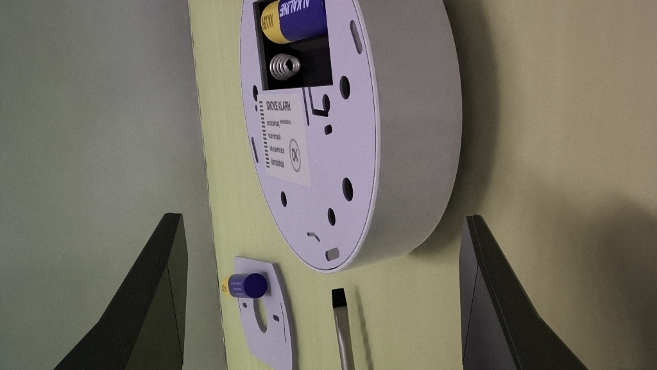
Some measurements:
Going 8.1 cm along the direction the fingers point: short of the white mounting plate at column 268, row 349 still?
Yes.

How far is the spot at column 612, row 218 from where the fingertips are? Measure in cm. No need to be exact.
6

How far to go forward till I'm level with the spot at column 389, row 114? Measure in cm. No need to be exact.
4

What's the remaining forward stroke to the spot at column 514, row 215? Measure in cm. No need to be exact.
4

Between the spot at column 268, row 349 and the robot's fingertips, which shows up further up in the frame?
The robot's fingertips.

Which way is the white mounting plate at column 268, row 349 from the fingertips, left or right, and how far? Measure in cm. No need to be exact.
left 3

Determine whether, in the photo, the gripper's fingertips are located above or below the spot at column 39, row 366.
Above.

